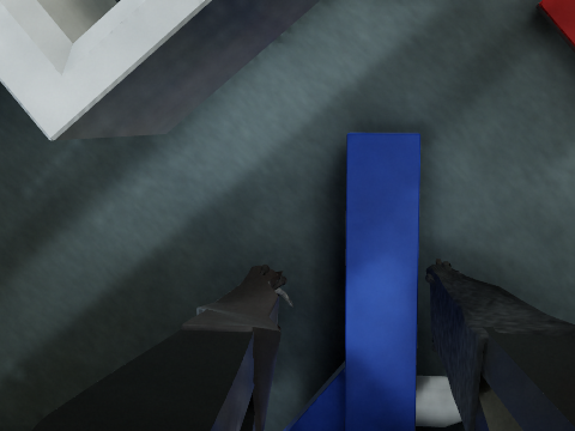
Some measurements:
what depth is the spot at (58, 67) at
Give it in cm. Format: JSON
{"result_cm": 7.0}
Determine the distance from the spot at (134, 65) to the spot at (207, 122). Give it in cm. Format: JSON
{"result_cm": 10.4}
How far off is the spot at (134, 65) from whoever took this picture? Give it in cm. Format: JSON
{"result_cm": 6.9}
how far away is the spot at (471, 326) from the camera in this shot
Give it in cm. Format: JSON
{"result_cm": 13.2}
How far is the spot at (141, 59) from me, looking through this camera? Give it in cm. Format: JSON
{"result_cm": 6.9}
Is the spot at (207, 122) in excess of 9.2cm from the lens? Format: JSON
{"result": true}
